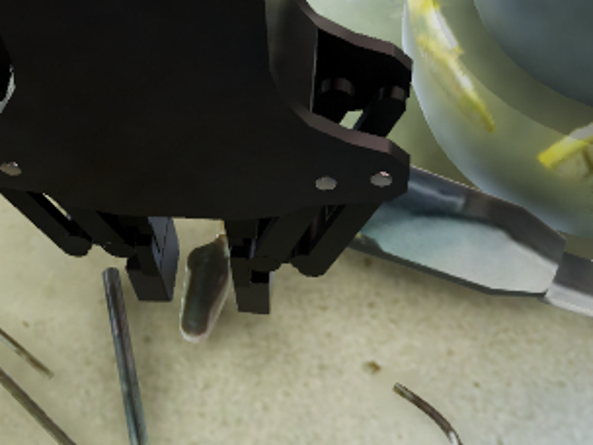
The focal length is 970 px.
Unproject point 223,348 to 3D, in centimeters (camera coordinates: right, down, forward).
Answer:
(-1.9, 3.2, 24.4)

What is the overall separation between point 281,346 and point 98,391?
0.047 meters

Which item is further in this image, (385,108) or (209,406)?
(209,406)

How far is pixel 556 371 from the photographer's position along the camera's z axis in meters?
0.240

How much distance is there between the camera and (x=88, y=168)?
0.181m

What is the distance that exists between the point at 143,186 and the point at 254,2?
5.5cm

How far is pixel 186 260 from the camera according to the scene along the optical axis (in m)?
0.257

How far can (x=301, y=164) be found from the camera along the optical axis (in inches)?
6.88

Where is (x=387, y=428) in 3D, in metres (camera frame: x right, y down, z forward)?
(0.022, 0.050, 0.232)

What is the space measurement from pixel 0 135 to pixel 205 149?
0.038m

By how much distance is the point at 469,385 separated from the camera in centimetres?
23.8

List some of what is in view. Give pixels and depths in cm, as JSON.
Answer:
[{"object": "short dark grey rod", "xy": [139, 422], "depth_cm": 22.8}]

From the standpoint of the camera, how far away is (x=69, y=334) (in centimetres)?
24.6

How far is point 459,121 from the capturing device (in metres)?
0.245

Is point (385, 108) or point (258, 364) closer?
point (385, 108)

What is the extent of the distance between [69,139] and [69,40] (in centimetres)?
2.7

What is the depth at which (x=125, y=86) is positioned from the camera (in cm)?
15.9
